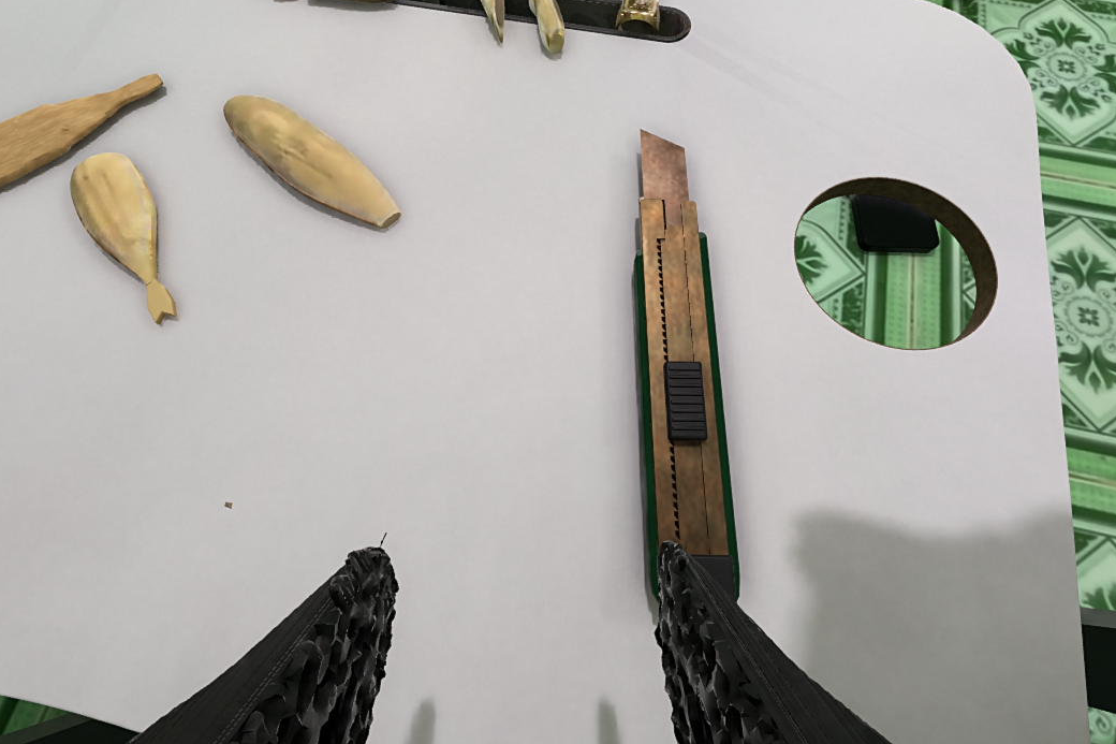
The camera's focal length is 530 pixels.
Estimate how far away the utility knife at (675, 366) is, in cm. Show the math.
Actual span ≈ 2.9 cm
Edge pixels: (638, 370), (718, 363)
Span in pixels = √((718 − 638)² + (370 − 363)²) = 80 px
Depth = focal length × actual span ÷ span in pixels = 530 × 2.9 ÷ 80 = 19.2 cm
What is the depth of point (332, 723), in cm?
8.1
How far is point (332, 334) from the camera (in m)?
0.207
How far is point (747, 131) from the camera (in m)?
0.236
